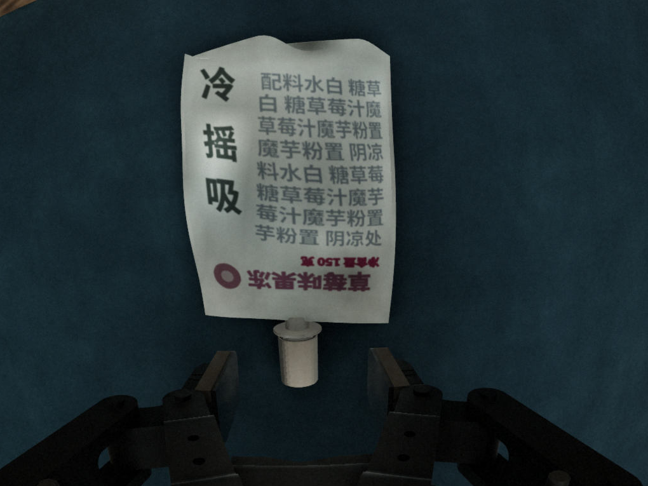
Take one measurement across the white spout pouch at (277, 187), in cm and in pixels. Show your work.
Actual span ≈ 8.2 cm
Edge pixels: (183, 191), (395, 184)
Apparent span = √((395 - 183)² + (191 - 184)²) = 212 px
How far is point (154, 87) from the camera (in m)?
0.164
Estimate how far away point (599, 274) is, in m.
0.174
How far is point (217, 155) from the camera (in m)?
0.150
